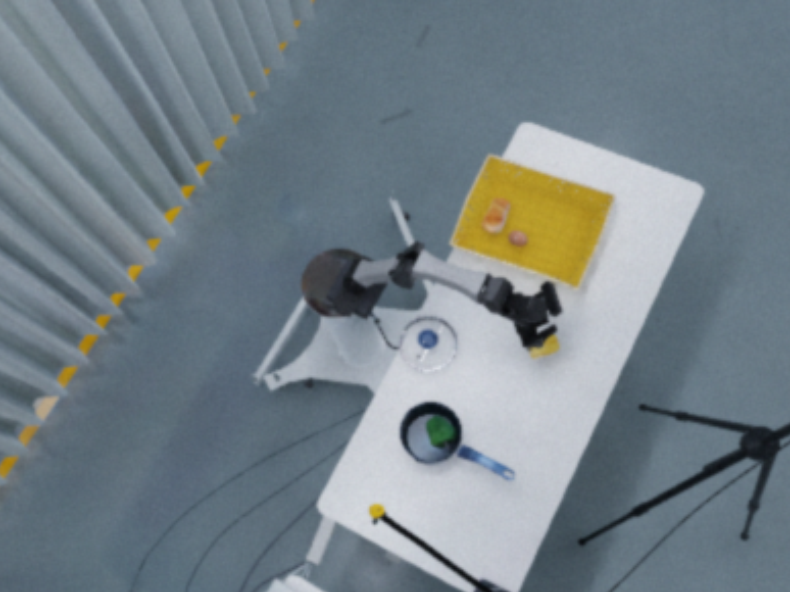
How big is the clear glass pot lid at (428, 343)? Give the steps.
Physical size ~ 16.7 cm
Edge pixels: (400, 343), (457, 343)
Size in the image = 457 - 400 = 57 px
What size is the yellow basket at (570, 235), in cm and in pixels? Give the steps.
Physical size ~ 41.6 cm
Edge pixels: (467, 198), (599, 243)
Size in the image = sqrt((599 - 467)**2 + (243 - 198)**2) = 139 px
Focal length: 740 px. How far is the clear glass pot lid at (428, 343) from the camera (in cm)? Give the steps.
Depth = focal length * physical size / size in the image = 740 * 16.7 / 57 = 216.8 cm
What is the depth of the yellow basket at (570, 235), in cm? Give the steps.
Depth = focal length * physical size / size in the image = 740 * 41.6 / 139 = 221.5 cm
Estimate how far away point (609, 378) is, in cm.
212.2
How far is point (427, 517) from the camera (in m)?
2.080
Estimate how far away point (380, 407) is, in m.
2.189
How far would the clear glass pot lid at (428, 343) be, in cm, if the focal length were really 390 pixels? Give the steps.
Depth = focal length * physical size / size in the image = 390 * 16.7 / 57 = 114.3 cm
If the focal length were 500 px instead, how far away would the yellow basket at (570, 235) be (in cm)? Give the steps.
Depth = focal length * physical size / size in the image = 500 * 41.6 / 139 = 149.6 cm
